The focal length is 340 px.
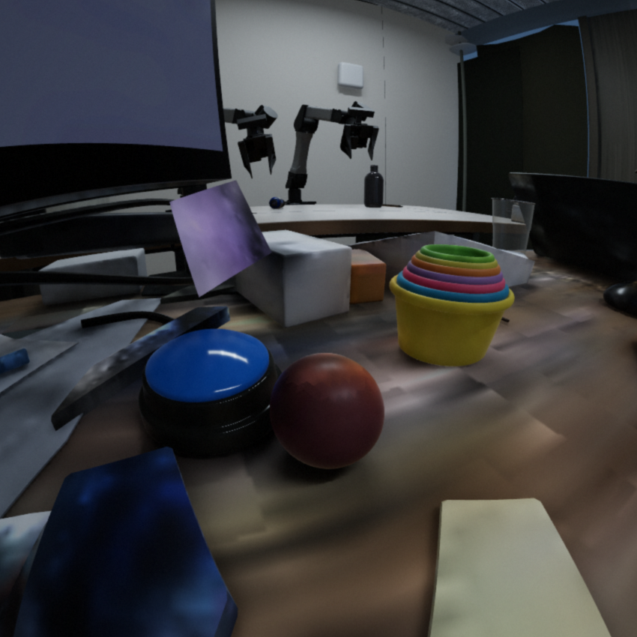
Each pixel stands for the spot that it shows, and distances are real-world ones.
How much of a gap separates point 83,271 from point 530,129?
253.4 centimetres

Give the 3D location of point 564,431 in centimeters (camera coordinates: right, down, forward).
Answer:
(12.7, 6.0, 13.7)

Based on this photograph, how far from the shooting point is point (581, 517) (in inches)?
3.44

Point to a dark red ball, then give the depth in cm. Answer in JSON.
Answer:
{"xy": [314, 408], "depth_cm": 11.1}

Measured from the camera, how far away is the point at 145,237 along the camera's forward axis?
1.004 ft

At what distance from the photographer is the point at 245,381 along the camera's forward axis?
14.4 centimetres

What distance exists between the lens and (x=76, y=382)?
180 millimetres

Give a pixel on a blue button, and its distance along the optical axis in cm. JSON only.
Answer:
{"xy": [229, 377], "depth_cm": 14.2}

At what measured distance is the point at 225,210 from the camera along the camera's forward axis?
0.189 meters

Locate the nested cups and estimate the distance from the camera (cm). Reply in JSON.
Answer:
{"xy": [435, 306], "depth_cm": 18.7}

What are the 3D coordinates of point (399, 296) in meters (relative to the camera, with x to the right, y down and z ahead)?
(0.051, -0.014, 0.207)

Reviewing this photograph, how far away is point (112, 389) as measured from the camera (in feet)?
0.572

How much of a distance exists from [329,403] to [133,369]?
14.4 centimetres

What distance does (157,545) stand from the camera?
78 mm

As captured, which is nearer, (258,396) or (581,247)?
(258,396)

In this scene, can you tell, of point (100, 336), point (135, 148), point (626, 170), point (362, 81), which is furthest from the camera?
point (362, 81)

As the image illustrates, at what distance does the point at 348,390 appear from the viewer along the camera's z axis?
11.4 centimetres

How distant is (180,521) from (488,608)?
9.6 centimetres

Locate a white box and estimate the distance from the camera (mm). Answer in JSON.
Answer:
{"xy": [322, 267], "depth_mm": 271}

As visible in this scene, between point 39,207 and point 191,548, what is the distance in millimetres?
133

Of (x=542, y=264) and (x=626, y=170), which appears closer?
(x=542, y=264)

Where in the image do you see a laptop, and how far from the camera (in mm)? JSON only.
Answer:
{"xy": [570, 216], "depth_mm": 489}
